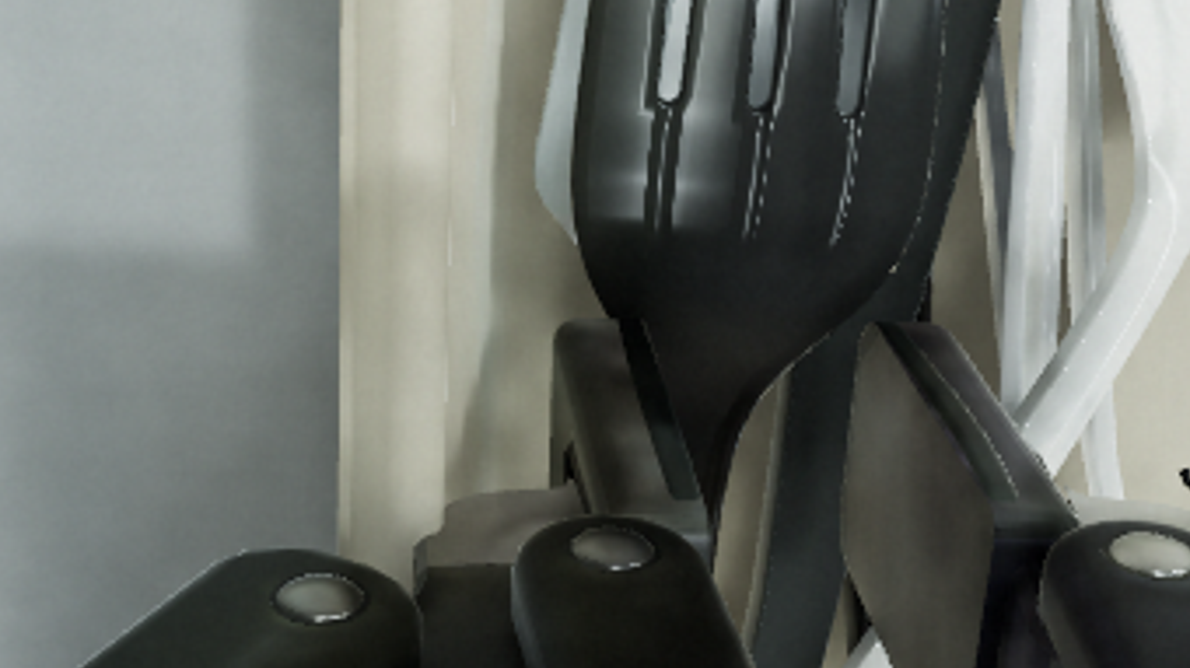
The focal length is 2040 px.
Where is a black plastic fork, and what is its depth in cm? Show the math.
Pixel: (726, 190)
Opposite edges: (581, 56), (937, 96)
Size in pixels = √((937 − 581)² + (96 − 56)²) = 358 px
Physical size ≈ 2.7 cm
Depth = focal length × physical size ÷ size in pixels = 2040 × 2.7 ÷ 358 = 15.4 cm
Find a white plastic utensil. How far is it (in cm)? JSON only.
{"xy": [1023, 215], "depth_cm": 17.2}
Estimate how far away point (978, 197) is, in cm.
19.4
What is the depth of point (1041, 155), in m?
0.175
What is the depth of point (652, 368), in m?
0.155
